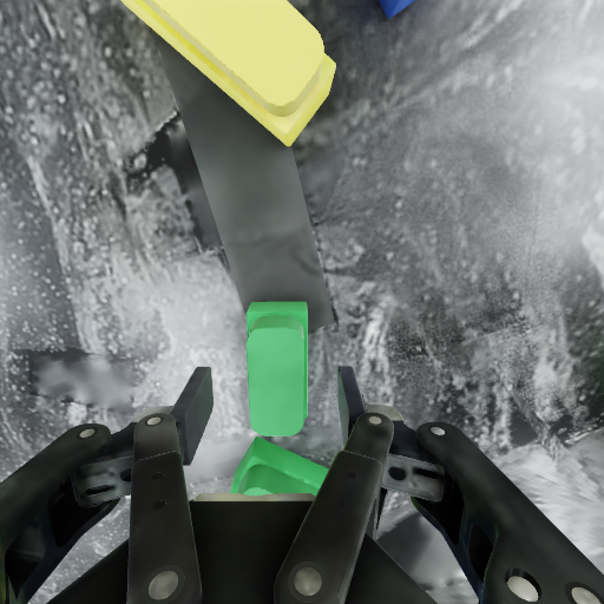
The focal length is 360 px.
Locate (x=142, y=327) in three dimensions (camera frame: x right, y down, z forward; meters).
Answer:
(-0.091, 0.014, 0.204)

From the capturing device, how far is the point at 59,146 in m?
0.177

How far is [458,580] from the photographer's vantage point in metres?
0.260

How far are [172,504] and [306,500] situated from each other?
0.103 ft

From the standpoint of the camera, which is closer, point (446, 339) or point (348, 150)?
point (348, 150)

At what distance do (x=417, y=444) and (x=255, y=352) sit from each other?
8.4 cm

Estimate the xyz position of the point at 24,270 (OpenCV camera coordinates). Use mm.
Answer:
(-151, -17, 195)

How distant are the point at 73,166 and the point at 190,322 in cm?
9.7

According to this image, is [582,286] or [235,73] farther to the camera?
[582,286]

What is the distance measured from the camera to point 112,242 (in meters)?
0.191

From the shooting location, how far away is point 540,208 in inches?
7.36

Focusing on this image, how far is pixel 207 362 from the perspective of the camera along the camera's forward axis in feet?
0.691

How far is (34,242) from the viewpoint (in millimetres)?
190

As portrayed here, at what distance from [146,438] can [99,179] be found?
13.9 cm

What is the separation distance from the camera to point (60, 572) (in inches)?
10.08

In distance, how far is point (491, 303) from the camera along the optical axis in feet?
0.661
